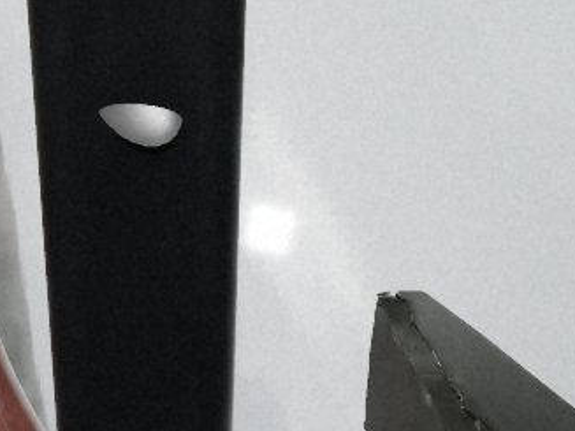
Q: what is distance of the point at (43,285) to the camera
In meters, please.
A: 0.235 meters
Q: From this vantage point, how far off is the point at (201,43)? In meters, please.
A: 0.107 meters
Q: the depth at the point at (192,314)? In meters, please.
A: 0.116 meters
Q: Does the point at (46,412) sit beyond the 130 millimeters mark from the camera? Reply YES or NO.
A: YES
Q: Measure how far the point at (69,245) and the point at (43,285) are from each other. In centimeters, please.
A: 12.7 centimeters
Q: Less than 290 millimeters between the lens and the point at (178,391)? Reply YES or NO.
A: YES
